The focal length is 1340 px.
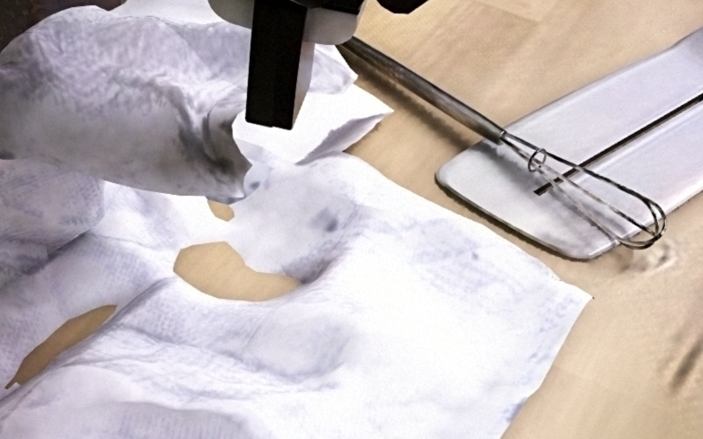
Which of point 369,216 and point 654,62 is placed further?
point 654,62

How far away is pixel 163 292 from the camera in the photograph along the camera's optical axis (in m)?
0.391

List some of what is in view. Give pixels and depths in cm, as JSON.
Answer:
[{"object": "spatula", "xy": [675, 155], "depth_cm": 46.6}, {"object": "metal utensil", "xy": [487, 131], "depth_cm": 45.7}]

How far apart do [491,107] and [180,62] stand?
16.0cm

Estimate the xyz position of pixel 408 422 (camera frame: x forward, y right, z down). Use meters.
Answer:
(0.366, 0.016, 0.055)

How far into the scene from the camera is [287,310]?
1.239 ft

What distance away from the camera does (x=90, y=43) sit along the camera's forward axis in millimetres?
351

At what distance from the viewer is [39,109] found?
33.2 centimetres

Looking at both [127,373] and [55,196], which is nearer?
[127,373]

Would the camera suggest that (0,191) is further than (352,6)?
Yes

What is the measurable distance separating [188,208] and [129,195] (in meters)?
0.019

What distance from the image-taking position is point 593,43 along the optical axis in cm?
52.2

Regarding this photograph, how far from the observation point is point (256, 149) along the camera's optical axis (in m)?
0.440

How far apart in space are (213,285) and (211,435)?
0.068 m

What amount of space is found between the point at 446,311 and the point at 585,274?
54mm

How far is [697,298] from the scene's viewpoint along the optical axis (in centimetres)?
41.7

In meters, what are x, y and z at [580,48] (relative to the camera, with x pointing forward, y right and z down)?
(0.519, 0.089, -0.066)

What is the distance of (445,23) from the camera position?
0.525m
